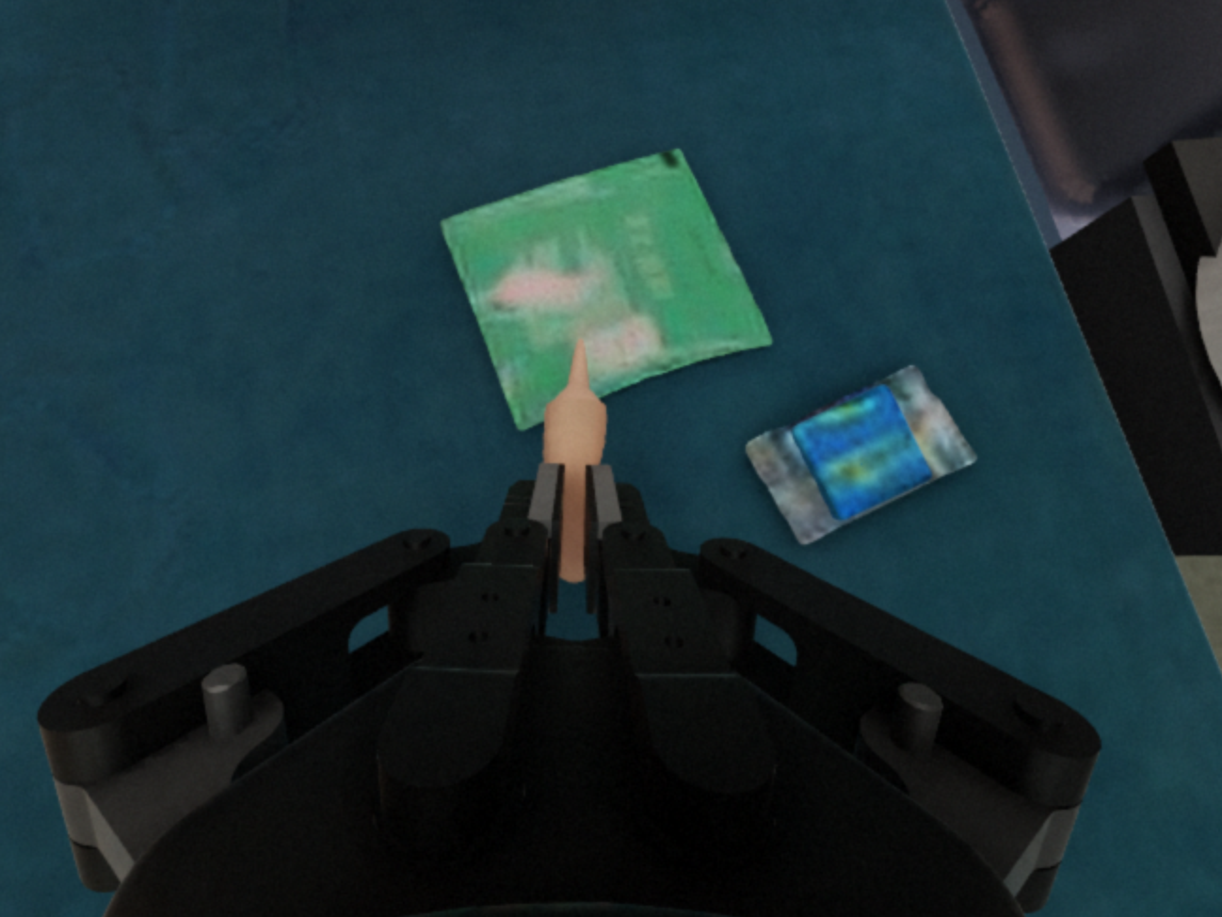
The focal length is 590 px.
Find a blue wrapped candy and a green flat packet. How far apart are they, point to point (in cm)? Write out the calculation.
Blue wrapped candy: pixel (844, 447), depth ≈ 19.6 cm
Green flat packet: pixel (545, 289), depth ≈ 21.4 cm
Offset in the image plane ≈ 11.5 cm
Depth offset = 21.4 − 19.6 = 1.8 cm
Distance = √(offset in the image plane² + depth offset²) = √(11.5² + 1.8²) = 11.6 cm
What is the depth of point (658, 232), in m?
0.221
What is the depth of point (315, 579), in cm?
9.6
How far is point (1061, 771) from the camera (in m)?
0.067
